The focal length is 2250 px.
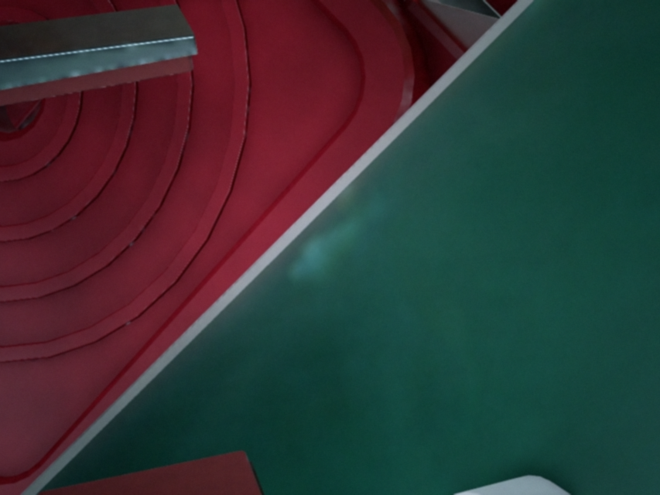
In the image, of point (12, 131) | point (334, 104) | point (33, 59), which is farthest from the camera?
point (12, 131)

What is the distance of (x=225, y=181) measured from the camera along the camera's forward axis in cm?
90.0

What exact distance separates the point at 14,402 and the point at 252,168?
0.143 metres

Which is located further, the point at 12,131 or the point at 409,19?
the point at 12,131

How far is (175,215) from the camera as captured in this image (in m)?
0.910

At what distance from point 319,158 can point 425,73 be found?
5.3 centimetres

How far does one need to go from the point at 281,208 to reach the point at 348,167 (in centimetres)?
3.2

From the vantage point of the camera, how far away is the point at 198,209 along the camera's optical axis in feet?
2.972

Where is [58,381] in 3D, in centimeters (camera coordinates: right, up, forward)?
(-11.2, -5.5, 92.7)

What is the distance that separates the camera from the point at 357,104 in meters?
0.879

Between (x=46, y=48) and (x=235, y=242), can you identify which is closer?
(x=46, y=48)

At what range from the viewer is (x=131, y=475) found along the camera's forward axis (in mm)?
441

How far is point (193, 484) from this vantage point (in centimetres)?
43.4

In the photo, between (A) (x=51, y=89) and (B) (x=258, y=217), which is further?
(B) (x=258, y=217)

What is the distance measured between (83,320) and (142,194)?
5.8 cm

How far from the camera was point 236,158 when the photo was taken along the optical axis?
35.37 inches

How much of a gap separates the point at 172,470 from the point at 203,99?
47.7 centimetres

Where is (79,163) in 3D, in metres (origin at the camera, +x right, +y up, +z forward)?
(-0.103, 0.034, 0.926)

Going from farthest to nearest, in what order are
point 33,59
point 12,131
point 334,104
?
point 12,131 → point 334,104 → point 33,59

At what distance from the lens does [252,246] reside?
2.925 ft

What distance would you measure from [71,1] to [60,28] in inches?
20.94

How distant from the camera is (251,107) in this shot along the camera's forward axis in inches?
35.38

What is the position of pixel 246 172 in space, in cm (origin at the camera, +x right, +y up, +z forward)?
(-3.3, 3.0, 89.9)
